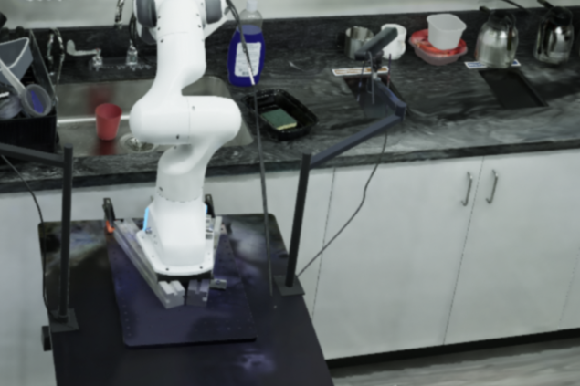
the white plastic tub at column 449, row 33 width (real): 12 centimetres
